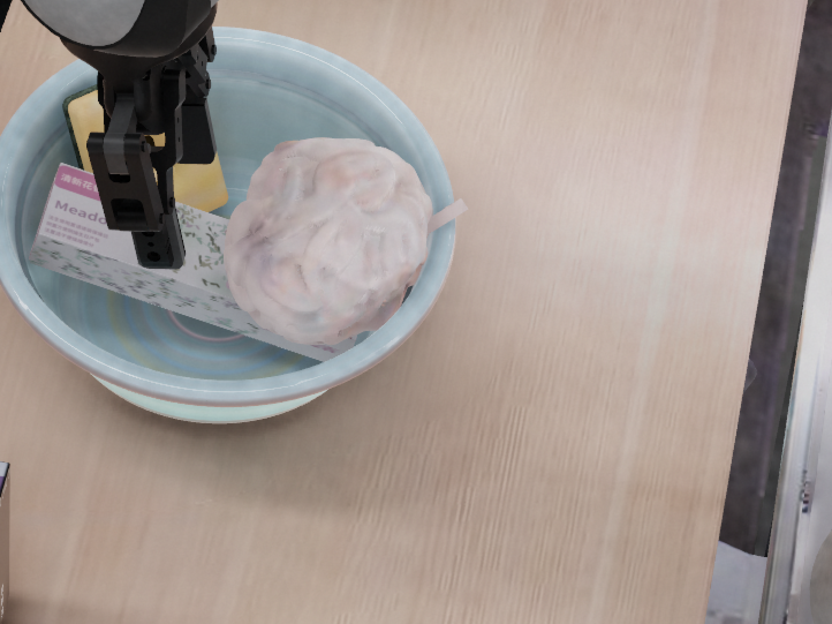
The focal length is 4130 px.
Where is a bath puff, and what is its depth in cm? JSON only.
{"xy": [346, 198], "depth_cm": 195.8}
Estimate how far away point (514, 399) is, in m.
2.039
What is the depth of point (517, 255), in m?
2.098
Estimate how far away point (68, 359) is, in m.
1.942
